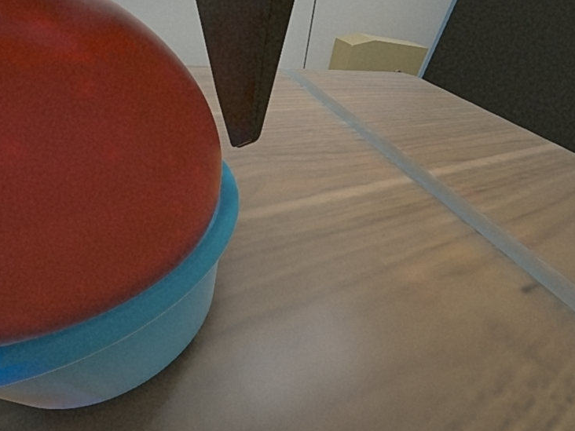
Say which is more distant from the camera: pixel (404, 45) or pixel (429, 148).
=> Pixel (404, 45).
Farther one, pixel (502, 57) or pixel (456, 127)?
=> Pixel (502, 57).
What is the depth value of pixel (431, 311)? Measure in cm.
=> 10.5 centimetres.
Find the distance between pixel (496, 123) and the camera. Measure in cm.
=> 28.0 centimetres.
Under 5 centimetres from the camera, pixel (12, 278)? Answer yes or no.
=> Yes.
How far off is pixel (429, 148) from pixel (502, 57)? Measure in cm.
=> 144.5 centimetres.
